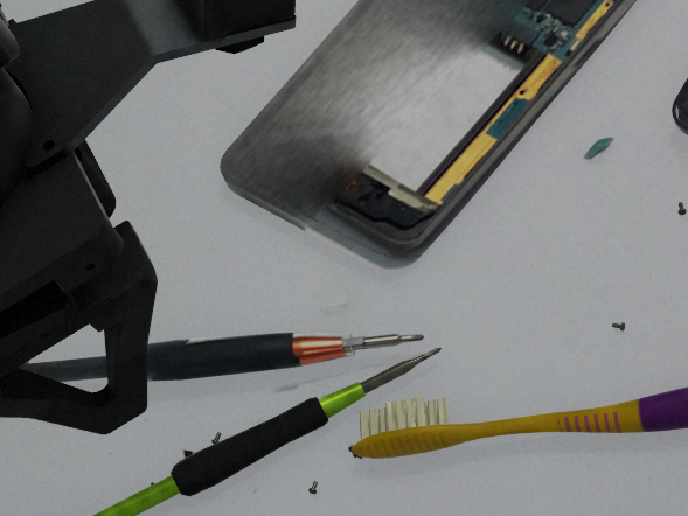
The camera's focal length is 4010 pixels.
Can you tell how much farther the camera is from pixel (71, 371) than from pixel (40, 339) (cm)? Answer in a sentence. I'd say 18.0 cm.
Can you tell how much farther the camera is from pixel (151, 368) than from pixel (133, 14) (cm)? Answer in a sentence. I'd say 16.8 cm.
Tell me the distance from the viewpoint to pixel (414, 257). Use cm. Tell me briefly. Approximately 119.4 cm.
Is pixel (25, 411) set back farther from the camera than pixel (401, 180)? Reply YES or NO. NO
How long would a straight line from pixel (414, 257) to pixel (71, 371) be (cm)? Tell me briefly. Roughly 10.8 cm in a straight line.
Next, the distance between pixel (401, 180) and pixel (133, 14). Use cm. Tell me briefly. Around 20.7 cm.
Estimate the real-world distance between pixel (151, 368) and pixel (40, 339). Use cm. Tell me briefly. Close to 17.4 cm.
